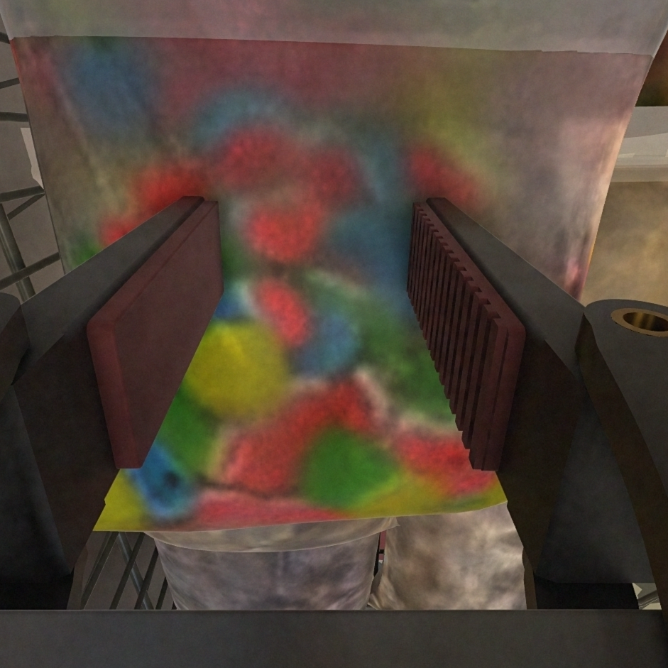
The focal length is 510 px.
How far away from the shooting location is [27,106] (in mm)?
116

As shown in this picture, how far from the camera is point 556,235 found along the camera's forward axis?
0.12 m

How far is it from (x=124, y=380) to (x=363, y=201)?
7.1 cm

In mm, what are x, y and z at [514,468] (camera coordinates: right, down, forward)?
(22, 16, 62)

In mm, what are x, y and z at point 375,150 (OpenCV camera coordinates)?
(9, -40, 110)

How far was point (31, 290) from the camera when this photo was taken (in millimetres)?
194

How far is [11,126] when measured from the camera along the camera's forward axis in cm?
36.6

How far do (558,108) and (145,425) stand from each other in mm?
109

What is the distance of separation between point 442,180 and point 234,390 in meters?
0.07

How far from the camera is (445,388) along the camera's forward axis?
84 mm

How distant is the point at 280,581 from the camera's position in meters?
0.27

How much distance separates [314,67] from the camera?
4.15 inches

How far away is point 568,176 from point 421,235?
4.3 cm

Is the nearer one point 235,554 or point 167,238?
point 167,238

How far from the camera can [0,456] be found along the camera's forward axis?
4.6 cm

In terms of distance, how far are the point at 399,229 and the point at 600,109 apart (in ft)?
0.17

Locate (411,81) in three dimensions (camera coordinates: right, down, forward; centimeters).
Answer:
(1.6, -5.4, 10.7)

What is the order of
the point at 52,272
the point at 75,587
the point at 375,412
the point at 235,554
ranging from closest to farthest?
the point at 75,587, the point at 375,412, the point at 235,554, the point at 52,272

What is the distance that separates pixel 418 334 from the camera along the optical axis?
125 millimetres

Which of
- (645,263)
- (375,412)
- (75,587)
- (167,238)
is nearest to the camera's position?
(75,587)

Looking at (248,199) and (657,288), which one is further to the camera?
(657,288)

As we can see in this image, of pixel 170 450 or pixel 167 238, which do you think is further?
pixel 170 450

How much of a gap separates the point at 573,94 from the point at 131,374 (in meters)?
0.11
